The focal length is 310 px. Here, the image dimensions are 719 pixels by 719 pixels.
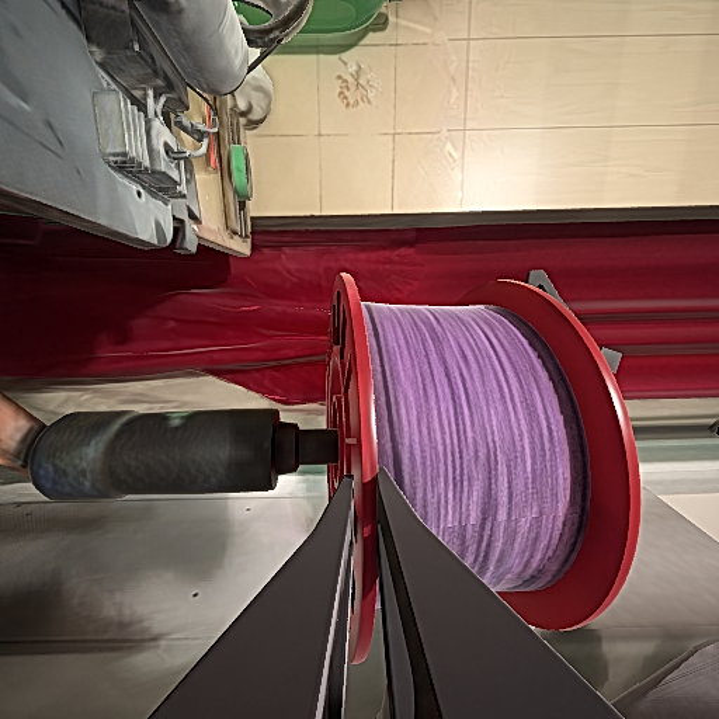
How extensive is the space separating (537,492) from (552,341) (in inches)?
2.62

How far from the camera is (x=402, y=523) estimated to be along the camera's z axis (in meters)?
0.068

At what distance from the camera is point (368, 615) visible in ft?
0.325

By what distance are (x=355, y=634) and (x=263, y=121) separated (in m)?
0.787

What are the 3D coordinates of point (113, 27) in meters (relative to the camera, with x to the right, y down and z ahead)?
(-0.179, -0.241, 0.226)

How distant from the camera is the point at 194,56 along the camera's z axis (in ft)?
0.830

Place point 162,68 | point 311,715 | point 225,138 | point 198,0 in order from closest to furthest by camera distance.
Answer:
point 311,715 < point 198,0 < point 162,68 < point 225,138

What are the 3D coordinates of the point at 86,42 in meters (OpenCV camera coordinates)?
(-0.199, -0.231, 0.227)

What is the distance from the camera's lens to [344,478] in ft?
0.324

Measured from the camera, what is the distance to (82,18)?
0.736 feet

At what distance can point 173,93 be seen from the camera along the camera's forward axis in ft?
0.910

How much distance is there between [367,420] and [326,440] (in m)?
0.092

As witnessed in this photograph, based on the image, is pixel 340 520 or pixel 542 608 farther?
pixel 542 608

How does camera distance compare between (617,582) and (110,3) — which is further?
(110,3)

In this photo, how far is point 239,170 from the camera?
1.733ft

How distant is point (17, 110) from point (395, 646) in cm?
31.2

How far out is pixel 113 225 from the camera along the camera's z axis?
248 mm
